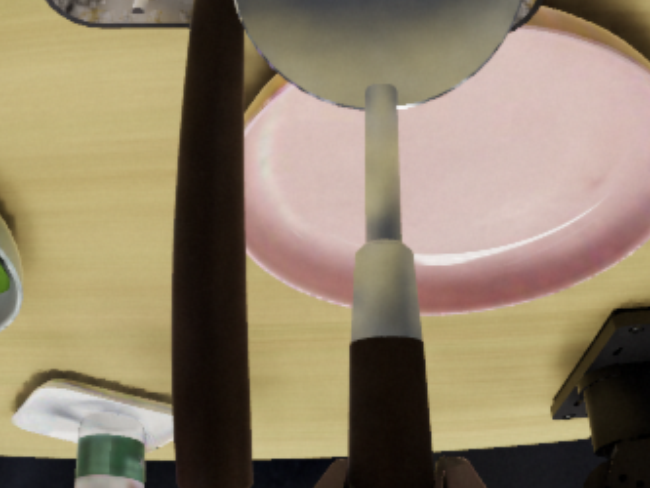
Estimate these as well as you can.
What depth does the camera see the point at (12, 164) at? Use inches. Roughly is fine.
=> 13
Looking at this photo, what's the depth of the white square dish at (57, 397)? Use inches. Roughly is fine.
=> 23
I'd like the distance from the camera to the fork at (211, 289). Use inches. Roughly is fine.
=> 5
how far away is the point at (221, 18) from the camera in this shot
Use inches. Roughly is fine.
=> 5
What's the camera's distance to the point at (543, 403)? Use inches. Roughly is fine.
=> 25
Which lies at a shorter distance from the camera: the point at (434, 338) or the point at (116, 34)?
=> point at (116, 34)
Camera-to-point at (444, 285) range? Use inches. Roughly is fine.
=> 16
